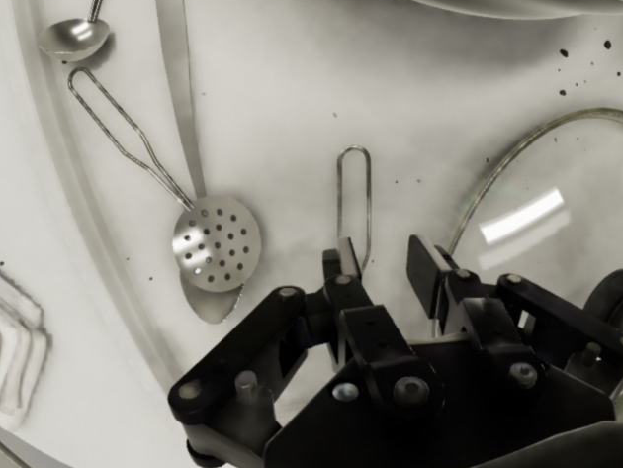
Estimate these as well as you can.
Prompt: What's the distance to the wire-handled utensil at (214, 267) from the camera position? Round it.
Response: roughly 19 centimetres

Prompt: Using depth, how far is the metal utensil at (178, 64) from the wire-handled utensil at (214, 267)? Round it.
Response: roughly 10 centimetres

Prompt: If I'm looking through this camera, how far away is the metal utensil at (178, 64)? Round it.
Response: roughly 16 centimetres

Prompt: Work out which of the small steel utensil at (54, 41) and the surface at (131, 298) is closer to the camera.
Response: the small steel utensil at (54, 41)

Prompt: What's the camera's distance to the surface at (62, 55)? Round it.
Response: roughly 13 centimetres

